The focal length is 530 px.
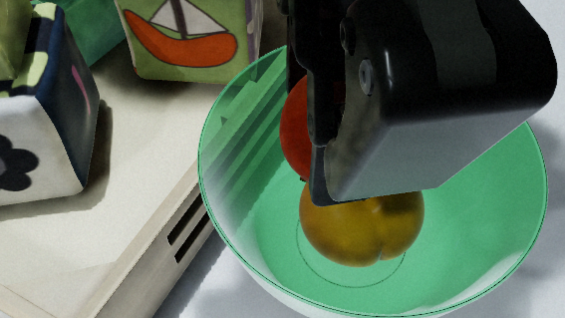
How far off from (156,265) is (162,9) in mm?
150

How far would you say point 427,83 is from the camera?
73mm

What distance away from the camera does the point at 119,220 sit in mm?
300

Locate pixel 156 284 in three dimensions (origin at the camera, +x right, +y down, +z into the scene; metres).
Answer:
(-0.062, 0.062, 0.261)

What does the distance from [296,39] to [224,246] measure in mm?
196

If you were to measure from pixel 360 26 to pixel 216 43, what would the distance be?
0.844 feet

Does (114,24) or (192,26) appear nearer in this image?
(192,26)

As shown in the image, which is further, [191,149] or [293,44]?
[191,149]

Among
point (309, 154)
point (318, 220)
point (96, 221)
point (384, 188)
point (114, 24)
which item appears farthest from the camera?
point (114, 24)

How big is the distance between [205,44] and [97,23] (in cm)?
8.8

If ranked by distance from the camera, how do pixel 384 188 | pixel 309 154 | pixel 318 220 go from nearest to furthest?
pixel 384 188 < pixel 309 154 < pixel 318 220

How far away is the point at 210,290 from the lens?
28.0 cm

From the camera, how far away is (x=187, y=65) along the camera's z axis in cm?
34.3

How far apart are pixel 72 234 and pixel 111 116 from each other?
8.6 centimetres

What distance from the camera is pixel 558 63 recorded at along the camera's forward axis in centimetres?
38.1

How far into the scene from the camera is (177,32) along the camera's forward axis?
12.66 inches

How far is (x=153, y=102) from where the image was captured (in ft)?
1.156

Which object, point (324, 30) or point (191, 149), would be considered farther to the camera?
point (191, 149)

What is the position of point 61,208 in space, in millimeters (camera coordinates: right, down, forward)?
(-127, 29, 305)

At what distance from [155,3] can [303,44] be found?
0.704ft

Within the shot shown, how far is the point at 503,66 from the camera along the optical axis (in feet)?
0.249

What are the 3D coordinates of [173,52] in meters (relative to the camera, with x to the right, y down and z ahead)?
(-0.068, -0.067, 0.335)

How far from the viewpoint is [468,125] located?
81mm
